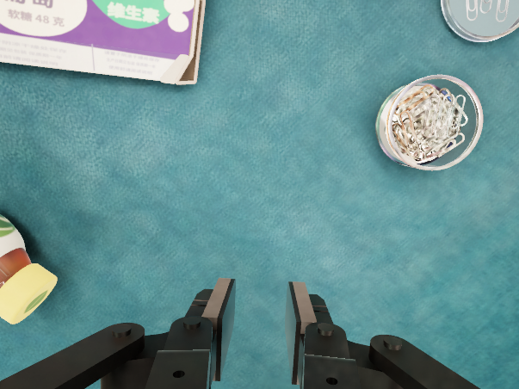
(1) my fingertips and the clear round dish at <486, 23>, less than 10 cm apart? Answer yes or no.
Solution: no
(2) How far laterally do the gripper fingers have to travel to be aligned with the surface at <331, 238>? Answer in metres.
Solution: 0.051 m to the right
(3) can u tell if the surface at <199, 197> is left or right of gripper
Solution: left
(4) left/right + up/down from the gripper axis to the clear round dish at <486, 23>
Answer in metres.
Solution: 0.152 m to the right / 0.145 m up
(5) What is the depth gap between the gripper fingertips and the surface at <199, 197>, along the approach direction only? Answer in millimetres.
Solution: about 138 mm
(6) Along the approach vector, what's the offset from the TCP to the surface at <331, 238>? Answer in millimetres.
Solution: about 136 mm
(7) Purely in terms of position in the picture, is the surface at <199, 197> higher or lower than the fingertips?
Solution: higher
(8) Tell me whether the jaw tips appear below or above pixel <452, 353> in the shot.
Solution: above
